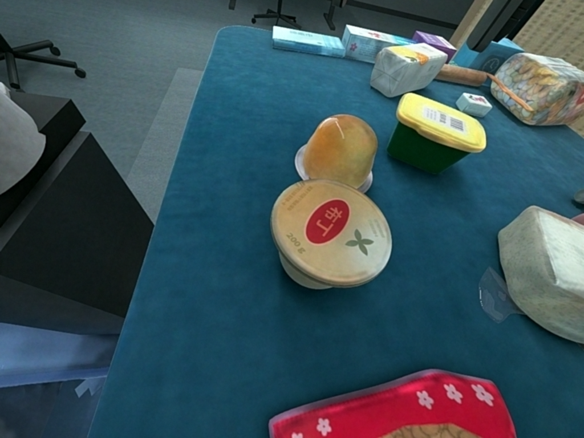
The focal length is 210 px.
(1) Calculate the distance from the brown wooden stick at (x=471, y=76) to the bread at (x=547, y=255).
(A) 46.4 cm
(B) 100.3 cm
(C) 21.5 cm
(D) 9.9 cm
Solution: (A)
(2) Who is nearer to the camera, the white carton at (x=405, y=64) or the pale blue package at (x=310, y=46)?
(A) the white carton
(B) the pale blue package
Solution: (A)
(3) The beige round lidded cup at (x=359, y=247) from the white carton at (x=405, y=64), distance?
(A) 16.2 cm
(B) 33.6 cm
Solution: (B)
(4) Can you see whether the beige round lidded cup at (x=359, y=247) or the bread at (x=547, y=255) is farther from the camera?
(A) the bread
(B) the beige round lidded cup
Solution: (A)
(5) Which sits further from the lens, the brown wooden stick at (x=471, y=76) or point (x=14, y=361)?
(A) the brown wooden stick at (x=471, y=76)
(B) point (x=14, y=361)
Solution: (A)
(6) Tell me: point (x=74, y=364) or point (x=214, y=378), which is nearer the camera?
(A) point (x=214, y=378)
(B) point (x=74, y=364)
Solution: (A)
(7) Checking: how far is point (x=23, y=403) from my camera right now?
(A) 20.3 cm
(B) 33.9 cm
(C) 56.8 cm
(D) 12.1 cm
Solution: (A)
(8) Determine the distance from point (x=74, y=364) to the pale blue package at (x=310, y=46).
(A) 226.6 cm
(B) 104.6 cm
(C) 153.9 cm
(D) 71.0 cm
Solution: (D)
